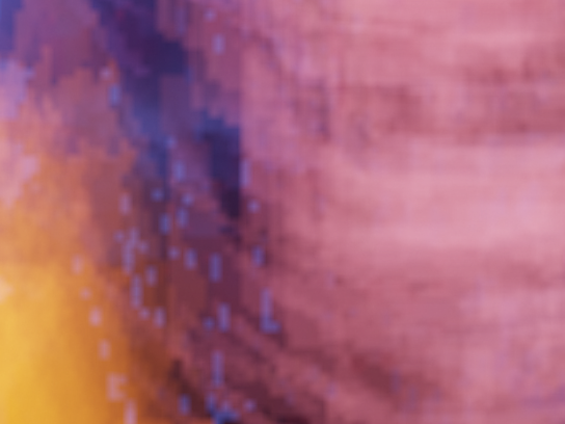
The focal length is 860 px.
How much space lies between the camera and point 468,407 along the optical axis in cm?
3.1

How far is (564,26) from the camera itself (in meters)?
0.023

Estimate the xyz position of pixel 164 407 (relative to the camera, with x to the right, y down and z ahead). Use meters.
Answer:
(-0.005, 0.008, 0.034)

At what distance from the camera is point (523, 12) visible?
0.023 meters

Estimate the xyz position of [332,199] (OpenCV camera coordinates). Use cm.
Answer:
(0.2, 0.0, 2.7)

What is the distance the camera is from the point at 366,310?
2.9 centimetres

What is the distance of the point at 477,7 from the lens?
0.92 inches

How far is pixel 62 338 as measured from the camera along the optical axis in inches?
1.36

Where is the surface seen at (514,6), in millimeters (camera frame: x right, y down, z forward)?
(6, -6, 23)

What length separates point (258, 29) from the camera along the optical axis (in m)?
0.025

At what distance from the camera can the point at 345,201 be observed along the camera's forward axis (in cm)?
2.7

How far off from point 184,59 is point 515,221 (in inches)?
0.45

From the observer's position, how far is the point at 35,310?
0.113 ft
